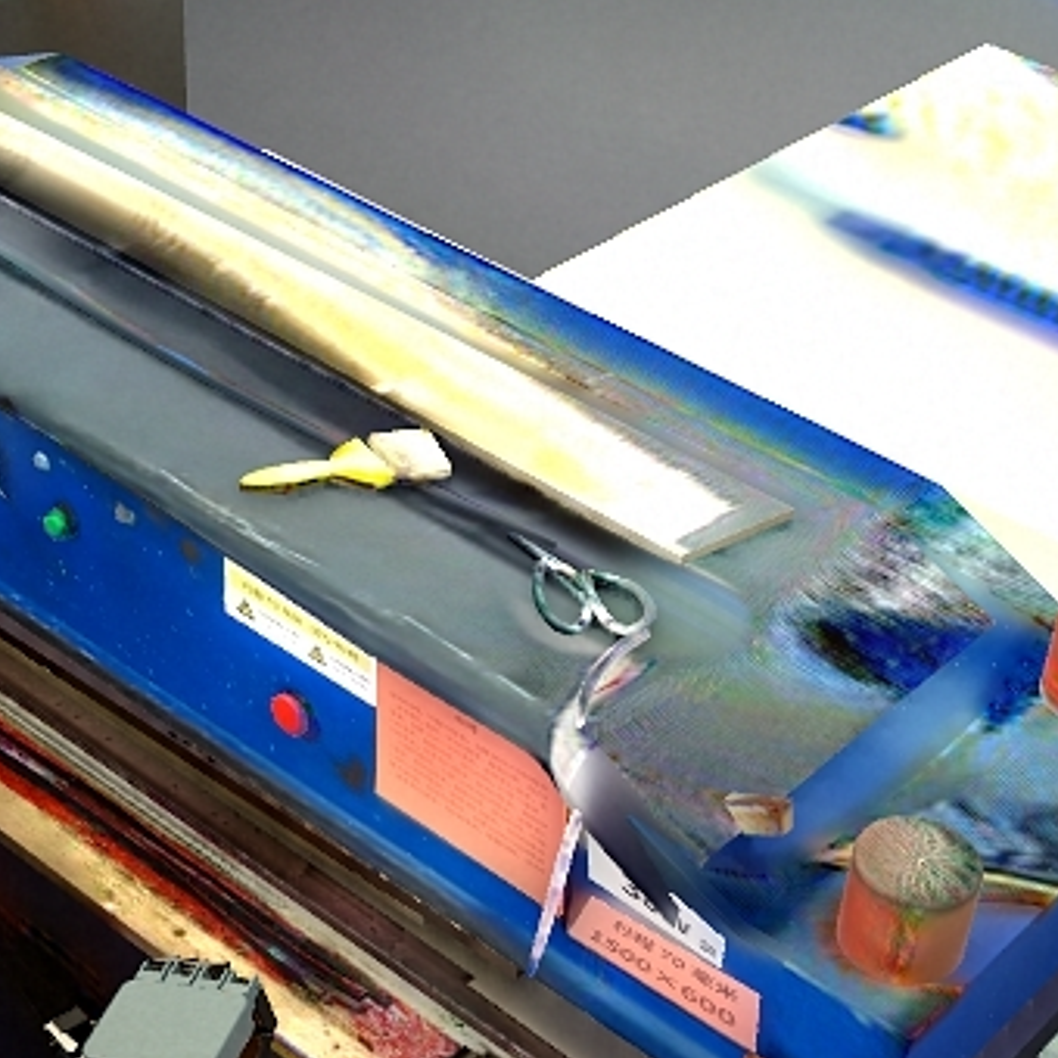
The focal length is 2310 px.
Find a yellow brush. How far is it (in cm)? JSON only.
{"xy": [378, 462], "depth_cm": 194.0}
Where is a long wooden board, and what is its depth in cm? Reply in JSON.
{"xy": [521, 418], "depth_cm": 200.4}
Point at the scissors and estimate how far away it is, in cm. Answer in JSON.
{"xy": [546, 558], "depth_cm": 185.5}
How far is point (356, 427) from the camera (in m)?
2.004
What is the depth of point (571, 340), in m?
2.144
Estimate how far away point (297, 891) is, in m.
2.011
